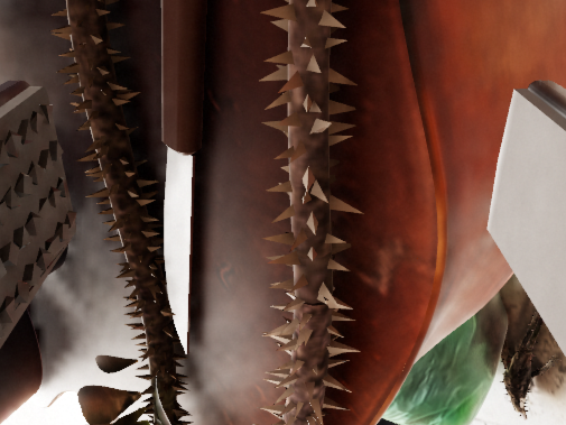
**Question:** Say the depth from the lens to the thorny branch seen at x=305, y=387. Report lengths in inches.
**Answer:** 8.6

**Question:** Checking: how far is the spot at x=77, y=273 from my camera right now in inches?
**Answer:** 14.7

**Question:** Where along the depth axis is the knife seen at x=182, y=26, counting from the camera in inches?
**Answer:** 8.0

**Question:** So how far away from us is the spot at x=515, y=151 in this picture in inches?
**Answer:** 3.3

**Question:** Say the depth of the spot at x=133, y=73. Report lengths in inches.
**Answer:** 9.9

